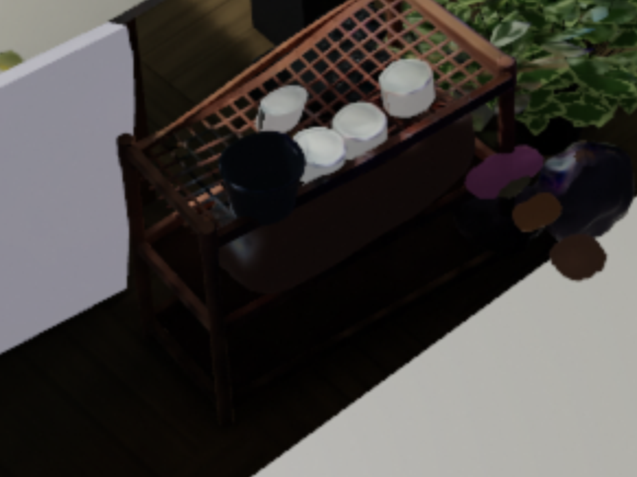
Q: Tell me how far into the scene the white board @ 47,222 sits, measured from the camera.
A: 3.61 m
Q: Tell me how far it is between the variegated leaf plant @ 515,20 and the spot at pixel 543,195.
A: 0.25 m
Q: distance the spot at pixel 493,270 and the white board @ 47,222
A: 0.58 m
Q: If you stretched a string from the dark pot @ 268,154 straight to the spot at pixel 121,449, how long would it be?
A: 0.42 m
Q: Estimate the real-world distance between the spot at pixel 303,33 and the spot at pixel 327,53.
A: 0.04 m
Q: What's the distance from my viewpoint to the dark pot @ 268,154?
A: 3.51 m
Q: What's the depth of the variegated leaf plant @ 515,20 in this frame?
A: 3.80 m
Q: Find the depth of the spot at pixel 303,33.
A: 3.65 m
